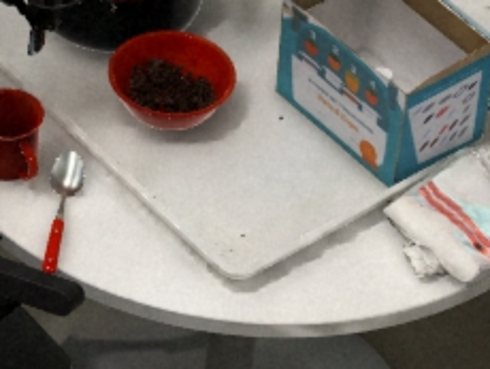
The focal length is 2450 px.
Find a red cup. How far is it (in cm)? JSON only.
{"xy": [22, 116], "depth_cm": 305.5}
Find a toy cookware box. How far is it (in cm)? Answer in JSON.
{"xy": [412, 126], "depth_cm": 302.9}
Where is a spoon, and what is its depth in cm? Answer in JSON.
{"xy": [71, 171], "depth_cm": 304.4}
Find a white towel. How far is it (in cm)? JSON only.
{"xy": [444, 207], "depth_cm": 303.3}
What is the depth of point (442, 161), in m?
3.102
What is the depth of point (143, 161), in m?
3.083
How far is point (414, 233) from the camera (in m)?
3.005
